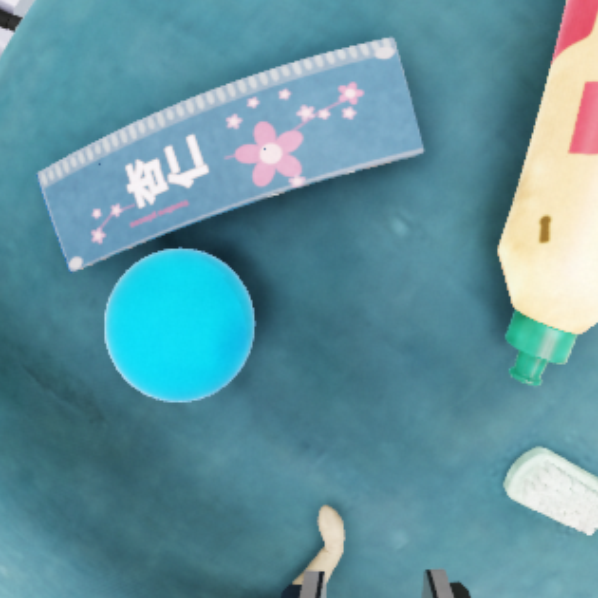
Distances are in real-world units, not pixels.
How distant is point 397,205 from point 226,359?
9.8 centimetres

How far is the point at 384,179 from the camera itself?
0.664 ft

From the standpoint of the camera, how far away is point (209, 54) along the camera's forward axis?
0.645 ft

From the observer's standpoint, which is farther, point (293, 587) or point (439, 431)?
point (439, 431)

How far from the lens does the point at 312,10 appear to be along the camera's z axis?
0.614 ft

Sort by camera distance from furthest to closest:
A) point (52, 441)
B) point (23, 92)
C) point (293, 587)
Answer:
point (52, 441)
point (23, 92)
point (293, 587)

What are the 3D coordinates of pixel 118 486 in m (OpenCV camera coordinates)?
(-0.112, 0.109, 0.260)

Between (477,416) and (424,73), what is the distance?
167mm

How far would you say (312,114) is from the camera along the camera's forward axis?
175mm

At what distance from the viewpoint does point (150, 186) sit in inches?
7.42

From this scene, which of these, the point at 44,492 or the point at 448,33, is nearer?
the point at 448,33

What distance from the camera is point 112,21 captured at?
19.6 cm

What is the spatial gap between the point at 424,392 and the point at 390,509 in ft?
0.246

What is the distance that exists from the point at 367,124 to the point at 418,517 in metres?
0.206

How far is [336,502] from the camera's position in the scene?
245mm

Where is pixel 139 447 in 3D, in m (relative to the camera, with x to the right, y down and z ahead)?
(-0.091, 0.080, 0.250)

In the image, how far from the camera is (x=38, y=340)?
0.791 feet

